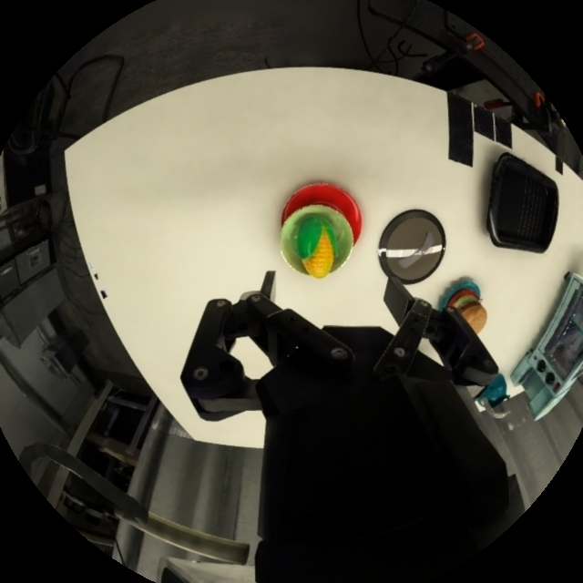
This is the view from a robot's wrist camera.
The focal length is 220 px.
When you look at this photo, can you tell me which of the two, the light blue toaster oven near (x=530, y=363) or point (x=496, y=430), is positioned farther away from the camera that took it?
The farther one is point (x=496, y=430).
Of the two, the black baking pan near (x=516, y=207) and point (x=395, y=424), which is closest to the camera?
Pretty sure it's point (x=395, y=424).
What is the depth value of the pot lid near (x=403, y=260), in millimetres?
About 273 mm.
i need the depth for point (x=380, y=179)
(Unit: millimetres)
236 mm.
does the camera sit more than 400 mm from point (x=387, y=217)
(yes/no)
no
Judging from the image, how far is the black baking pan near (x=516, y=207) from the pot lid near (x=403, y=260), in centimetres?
Estimated: 27.0 cm.
